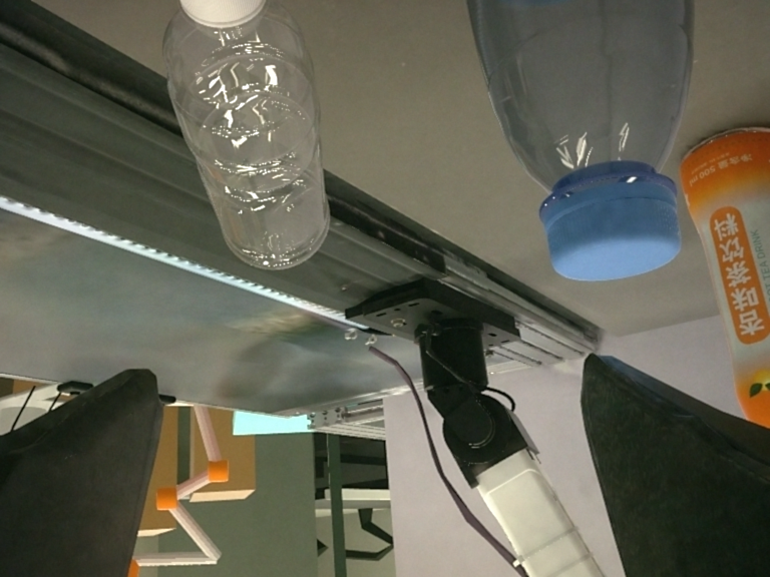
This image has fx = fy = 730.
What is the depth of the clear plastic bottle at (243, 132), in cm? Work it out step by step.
Real size ≈ 5.9 cm
Endpoints: (186, 141), (320, 121)
Size in the image = √((320 - 186)² + (141 - 121)²) = 135 px
Depth = focal length × real size / size in the image = 730 × 5.9 / 135 = 31.9 cm
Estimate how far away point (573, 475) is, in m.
0.94
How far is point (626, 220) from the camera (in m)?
0.16
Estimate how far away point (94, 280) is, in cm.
58.5
